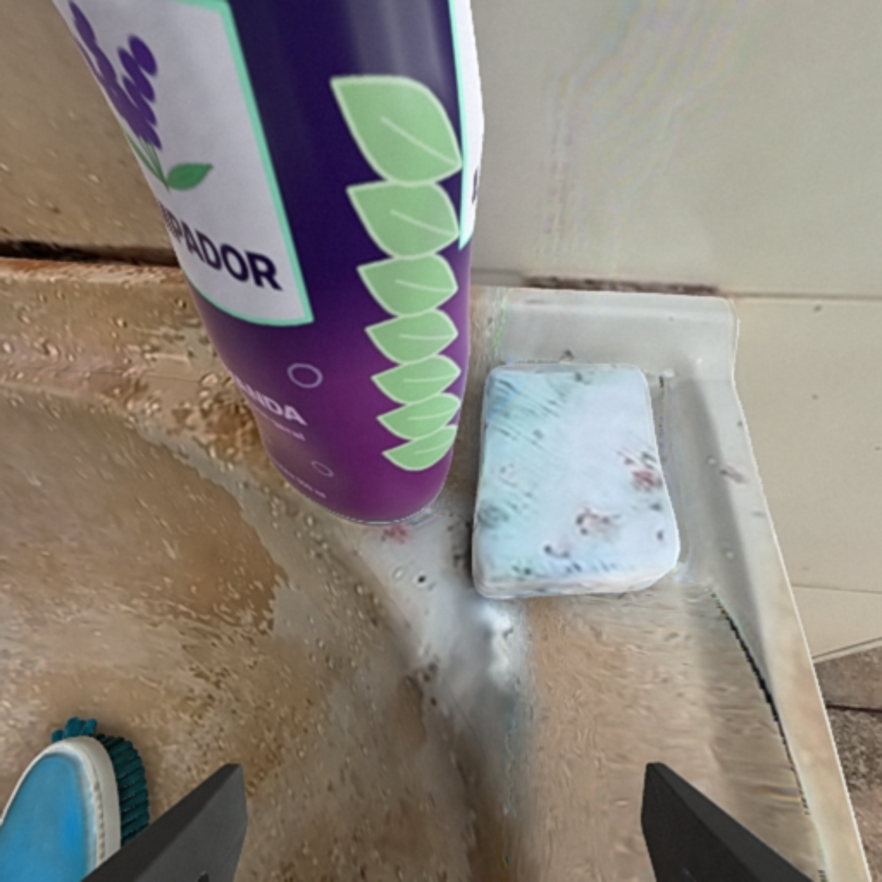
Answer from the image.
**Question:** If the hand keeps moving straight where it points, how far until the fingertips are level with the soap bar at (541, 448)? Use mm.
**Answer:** About 76 mm, forward only.

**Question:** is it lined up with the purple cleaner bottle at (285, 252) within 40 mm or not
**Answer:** No

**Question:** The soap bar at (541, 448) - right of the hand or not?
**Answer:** Yes

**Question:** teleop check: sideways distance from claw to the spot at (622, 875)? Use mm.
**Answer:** Approximately 42 mm to the right.

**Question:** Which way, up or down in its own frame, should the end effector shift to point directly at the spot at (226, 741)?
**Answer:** The gripper should go down.

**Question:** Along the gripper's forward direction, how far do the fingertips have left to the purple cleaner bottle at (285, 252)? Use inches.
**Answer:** 0.2 in forward.

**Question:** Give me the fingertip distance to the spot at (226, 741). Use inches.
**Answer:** It's 10.3 in.

